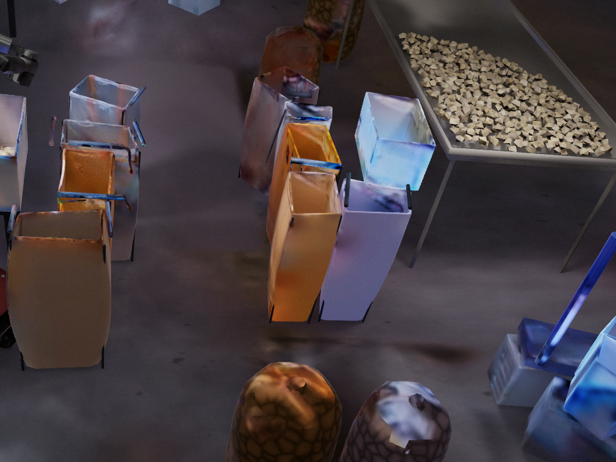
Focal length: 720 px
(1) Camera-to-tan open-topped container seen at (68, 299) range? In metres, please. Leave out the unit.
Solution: 2.49
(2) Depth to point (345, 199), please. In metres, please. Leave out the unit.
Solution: 2.78
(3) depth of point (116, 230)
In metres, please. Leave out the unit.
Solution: 3.11
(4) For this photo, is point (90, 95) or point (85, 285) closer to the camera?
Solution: point (85, 285)
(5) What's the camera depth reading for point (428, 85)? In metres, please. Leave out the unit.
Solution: 3.40
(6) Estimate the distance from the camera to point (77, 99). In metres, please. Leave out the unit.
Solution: 3.07
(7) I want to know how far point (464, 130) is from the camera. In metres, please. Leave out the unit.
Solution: 3.15
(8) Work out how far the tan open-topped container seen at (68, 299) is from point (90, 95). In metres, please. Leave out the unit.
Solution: 1.16
